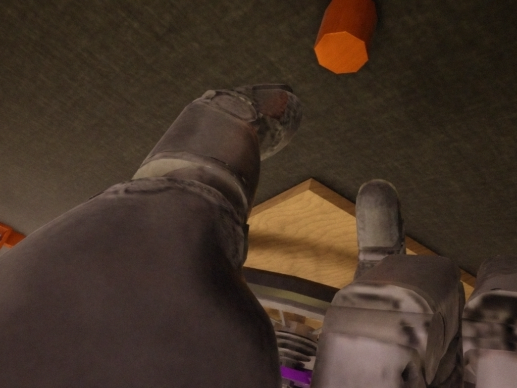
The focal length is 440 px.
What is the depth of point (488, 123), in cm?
17.8
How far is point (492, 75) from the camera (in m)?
0.16
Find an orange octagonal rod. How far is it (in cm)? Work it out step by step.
Pixel: (339, 51)
Opposite edges: (319, 29), (373, 41)
Apparent span = √((373 − 319)² + (41 − 29)²) = 55 px
Actual span ≈ 1.8 cm
Depth = focal length × actual span / apparent span = 440 × 1.8 / 55 = 14.4 cm
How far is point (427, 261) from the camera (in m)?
0.08
